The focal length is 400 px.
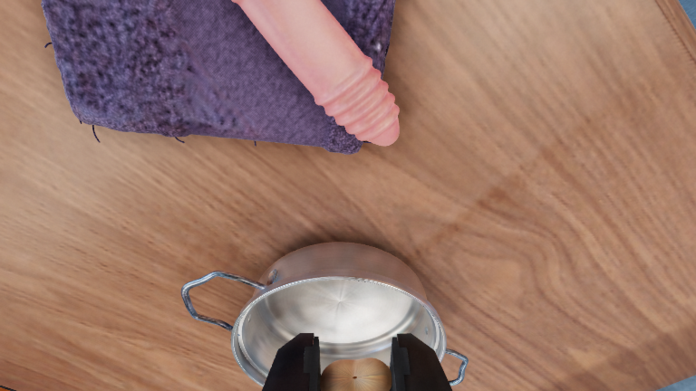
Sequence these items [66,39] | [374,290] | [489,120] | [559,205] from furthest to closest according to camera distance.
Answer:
[374,290] → [559,205] → [489,120] → [66,39]

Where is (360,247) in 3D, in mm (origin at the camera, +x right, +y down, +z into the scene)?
(5, 23, 179)

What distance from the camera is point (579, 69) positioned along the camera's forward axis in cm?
14.1

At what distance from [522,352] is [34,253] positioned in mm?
267

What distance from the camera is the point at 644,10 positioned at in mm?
130

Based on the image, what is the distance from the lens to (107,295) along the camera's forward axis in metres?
0.209

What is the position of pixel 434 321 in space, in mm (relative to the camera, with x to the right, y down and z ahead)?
(39, 57, 179)

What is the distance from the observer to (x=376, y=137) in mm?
131

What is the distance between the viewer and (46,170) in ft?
0.541

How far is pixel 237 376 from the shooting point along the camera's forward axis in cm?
25.3

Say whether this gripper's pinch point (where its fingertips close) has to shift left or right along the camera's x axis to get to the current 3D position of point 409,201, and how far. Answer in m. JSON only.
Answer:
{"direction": "right", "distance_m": 0.024}

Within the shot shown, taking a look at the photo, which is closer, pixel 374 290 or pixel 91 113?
pixel 91 113

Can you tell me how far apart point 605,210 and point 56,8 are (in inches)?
8.48

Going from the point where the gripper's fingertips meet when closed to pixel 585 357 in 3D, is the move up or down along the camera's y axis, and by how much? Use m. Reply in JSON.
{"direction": "down", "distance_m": 0.050}

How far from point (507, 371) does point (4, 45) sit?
293 millimetres

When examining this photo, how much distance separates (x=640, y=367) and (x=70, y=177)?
0.328 m

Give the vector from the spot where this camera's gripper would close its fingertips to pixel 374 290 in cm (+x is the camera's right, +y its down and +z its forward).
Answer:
(1.1, 0.0, 8.2)

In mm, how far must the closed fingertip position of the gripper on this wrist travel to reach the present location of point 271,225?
79

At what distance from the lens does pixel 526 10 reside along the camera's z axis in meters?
0.130

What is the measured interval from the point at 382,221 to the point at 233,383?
161mm

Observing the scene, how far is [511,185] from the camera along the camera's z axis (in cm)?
16.9

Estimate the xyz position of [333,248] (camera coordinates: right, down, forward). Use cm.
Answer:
(-0.6, 2.3, 17.6)

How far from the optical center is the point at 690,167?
0.539ft

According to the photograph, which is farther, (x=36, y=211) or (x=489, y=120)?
(x=36, y=211)

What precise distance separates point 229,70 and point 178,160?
0.055m

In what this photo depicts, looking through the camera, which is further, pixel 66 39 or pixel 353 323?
pixel 353 323

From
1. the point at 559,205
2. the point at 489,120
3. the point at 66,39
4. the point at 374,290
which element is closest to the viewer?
the point at 66,39
